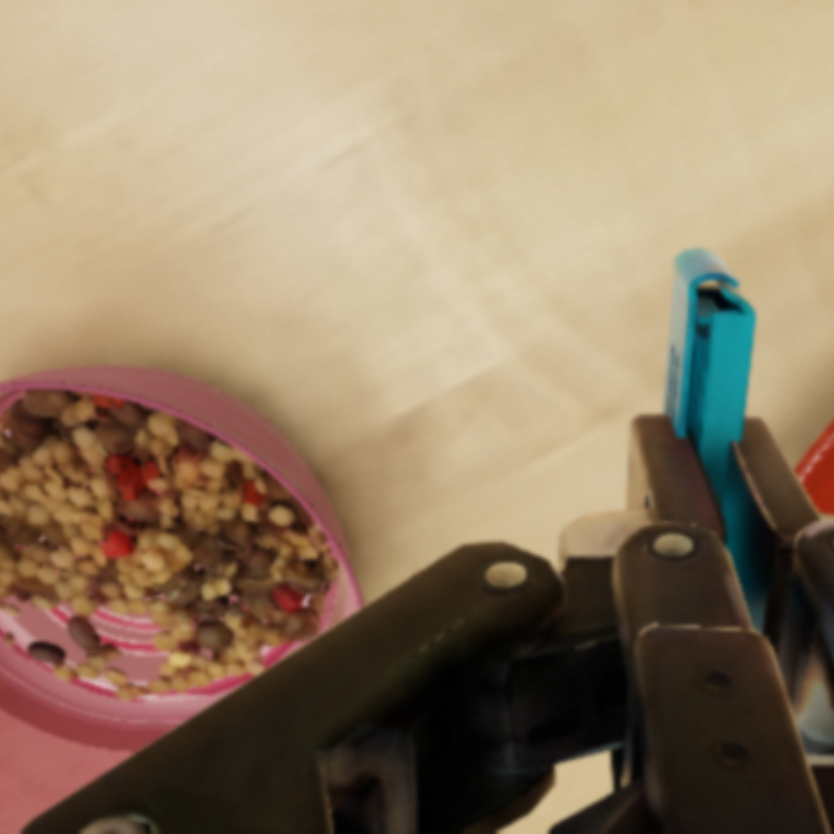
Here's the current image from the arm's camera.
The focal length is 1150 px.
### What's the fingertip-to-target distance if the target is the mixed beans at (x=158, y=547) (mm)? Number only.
149

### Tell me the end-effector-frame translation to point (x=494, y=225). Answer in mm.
left: 28, then up: 13, then forward: 99

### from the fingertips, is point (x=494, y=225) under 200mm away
yes

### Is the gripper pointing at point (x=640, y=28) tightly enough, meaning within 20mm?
no

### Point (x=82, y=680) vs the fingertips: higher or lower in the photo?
lower

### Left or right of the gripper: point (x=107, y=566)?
left

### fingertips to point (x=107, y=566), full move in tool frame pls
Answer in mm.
left: 121, then down: 65, then forward: 89

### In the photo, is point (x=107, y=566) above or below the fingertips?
below

